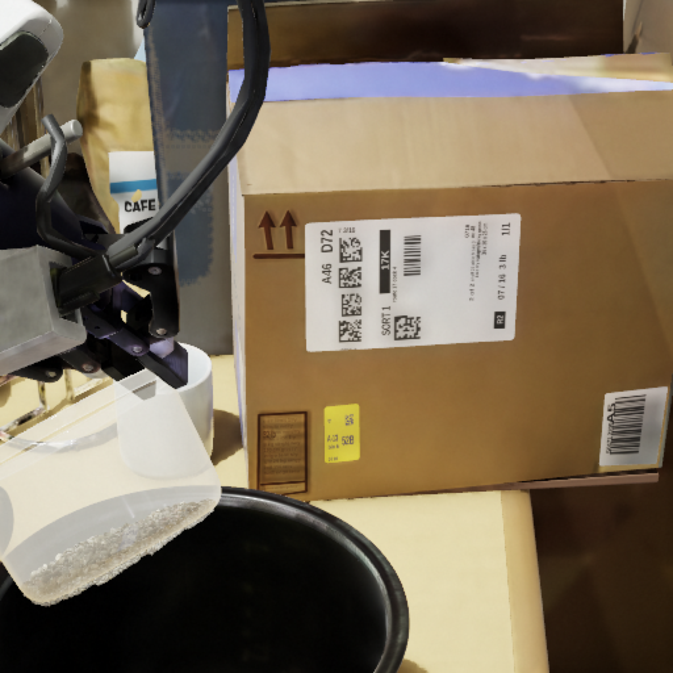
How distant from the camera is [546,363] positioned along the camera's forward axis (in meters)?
1.12

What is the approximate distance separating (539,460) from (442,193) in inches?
9.73

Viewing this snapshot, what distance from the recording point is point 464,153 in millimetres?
1052

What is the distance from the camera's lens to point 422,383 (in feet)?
3.66

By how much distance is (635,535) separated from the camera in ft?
4.59

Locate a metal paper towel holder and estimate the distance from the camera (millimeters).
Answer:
[33,414], 1247 millimeters

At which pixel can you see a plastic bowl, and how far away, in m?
(104, 490), 0.718 m

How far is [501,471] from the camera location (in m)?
1.17

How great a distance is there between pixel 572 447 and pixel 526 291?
149mm

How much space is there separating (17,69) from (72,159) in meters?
0.88

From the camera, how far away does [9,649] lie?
0.86 meters

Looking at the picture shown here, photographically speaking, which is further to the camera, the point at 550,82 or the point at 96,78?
the point at 96,78

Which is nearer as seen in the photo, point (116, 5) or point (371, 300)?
point (371, 300)

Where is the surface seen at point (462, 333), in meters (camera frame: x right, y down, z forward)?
(0.092, -0.002, 1.098)

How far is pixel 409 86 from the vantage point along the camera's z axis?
1070 millimetres

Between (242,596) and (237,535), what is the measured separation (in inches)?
1.84

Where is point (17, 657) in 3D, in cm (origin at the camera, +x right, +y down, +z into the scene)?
(-18.5, 18.6, 87.2)

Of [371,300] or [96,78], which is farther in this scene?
[96,78]

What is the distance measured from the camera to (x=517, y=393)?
3.710ft
